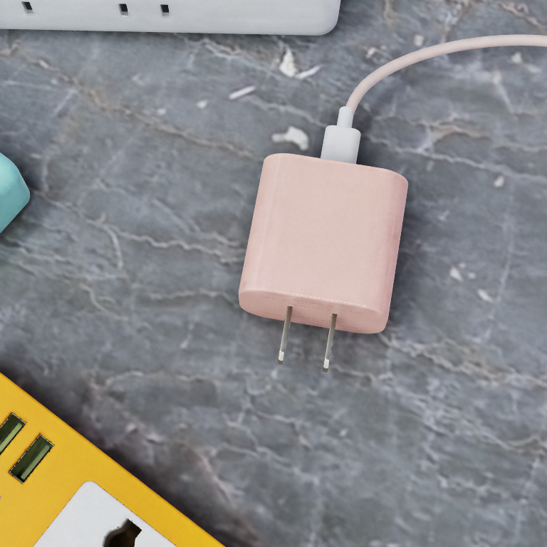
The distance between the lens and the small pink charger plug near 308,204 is 32.7 cm.
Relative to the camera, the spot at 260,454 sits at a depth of 33.3 cm.
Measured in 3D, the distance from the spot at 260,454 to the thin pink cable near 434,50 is 13.2 cm.
